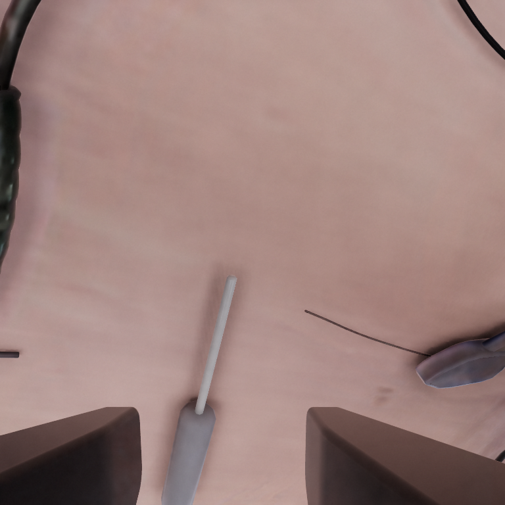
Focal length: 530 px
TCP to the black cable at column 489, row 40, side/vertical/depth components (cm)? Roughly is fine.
8 centimetres right, then 7 centimetres up, then 12 centimetres forward.
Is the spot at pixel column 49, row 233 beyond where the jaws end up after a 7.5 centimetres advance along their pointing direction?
Yes.
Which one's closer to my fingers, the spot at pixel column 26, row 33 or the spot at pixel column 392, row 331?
The spot at pixel column 26, row 33.
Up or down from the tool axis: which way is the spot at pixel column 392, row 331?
Down.
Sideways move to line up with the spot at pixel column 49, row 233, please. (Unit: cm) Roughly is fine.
7 centimetres left.
